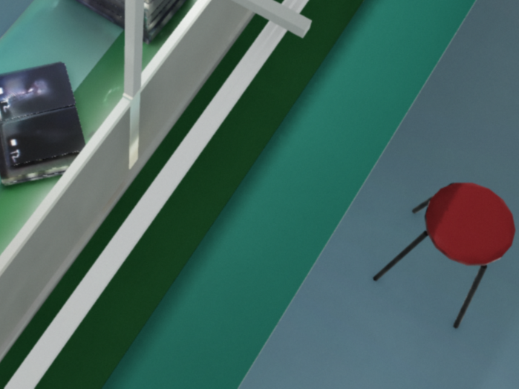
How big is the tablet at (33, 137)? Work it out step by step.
True size ≈ 25.5 cm
Endpoints: (3, 144), (81, 127)
Apparent size = sqrt((81 - 3)^2 + (144 - 127)^2) = 80 px
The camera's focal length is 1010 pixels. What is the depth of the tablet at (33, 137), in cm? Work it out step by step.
Distance from the camera = focal length * true size / apparent size = 1010 * 25.5 / 80 = 321.9 cm
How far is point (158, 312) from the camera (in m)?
3.018
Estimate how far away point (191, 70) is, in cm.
319.4
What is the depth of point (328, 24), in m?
3.501
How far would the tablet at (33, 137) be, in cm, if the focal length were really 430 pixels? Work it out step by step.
Distance from the camera = focal length * true size / apparent size = 430 * 25.5 / 80 = 137.1 cm
